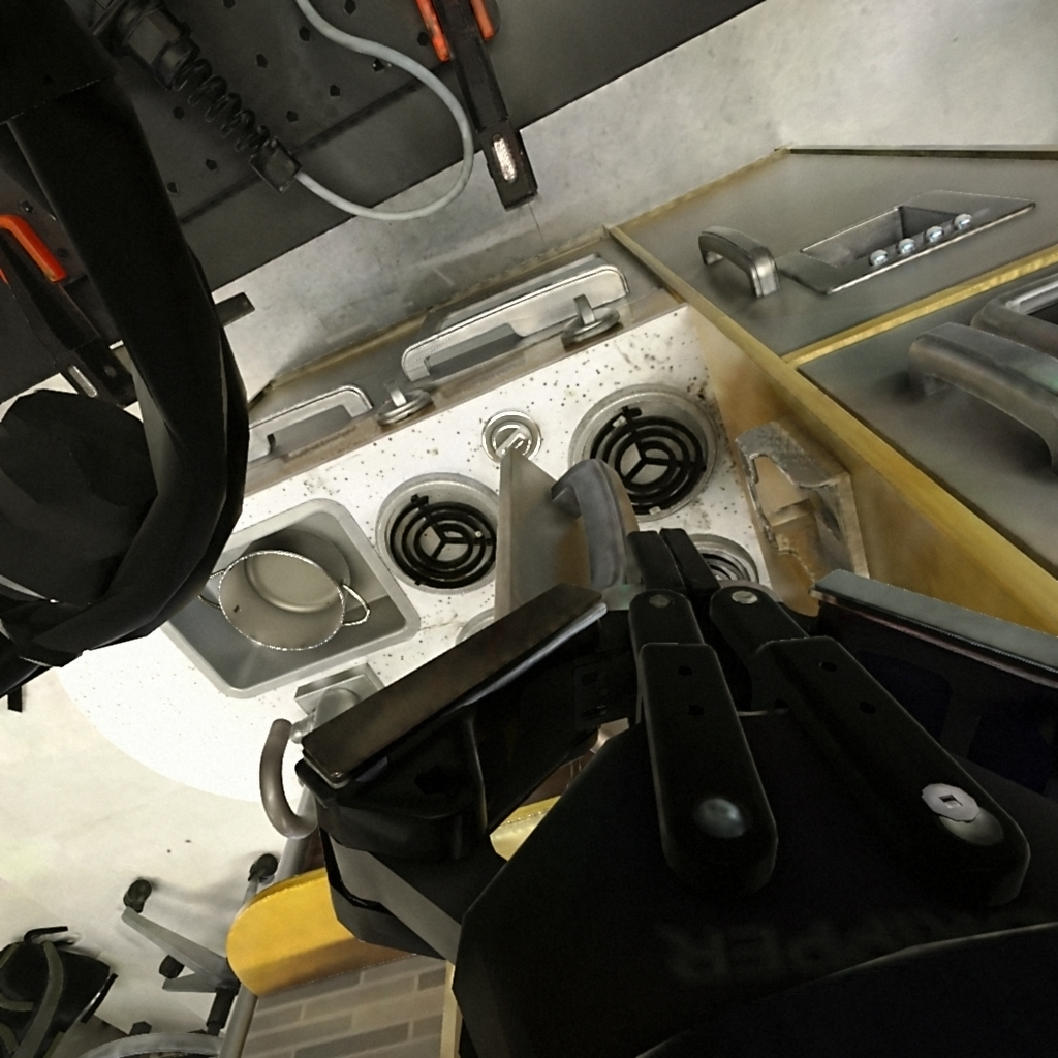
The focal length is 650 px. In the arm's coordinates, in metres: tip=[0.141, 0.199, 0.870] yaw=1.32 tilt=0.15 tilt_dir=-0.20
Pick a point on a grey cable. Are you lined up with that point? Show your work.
Grey cable: pixel (409, 65)
Going straight down, the gripper lands at: (537, 215)
Error right in the image ≈ -0.077 m
Error up in the image ≈ 0.127 m
Image right, in the arm's axes = (cos(yaw), sin(yaw)) = (cos(1.32), sin(1.32)) = (0.248, 0.969)
Image up, in the arm's axes = (-sin(yaw), cos(yaw)) = (-0.969, 0.248)
Move = error right × image right + error up × image up = -0.077 × (0.248, 0.969) + 0.127 × (-0.969, 0.248) = (-0.142, -0.043) m
Goal = tip + move = (0.141, 0.199) + (-0.142, -0.043) = (-0.001, 0.156) m
Length of the move = √((-0.142)² + (-0.043)²) = 0.148 m
Lined up (within 0.02 m)? 0.148 ≥ 0.02, so no
